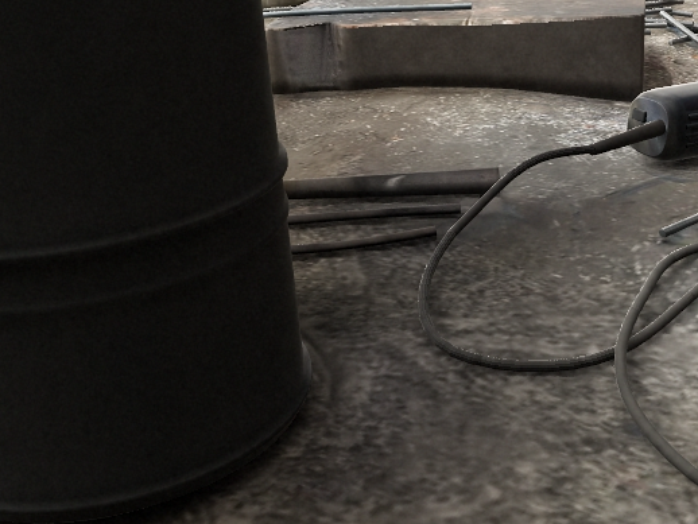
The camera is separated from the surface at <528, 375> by 51 cm.
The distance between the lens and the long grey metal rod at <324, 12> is 98 cm.
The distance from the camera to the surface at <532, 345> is 54 cm.
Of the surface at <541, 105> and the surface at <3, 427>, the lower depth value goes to the surface at <3, 427>.
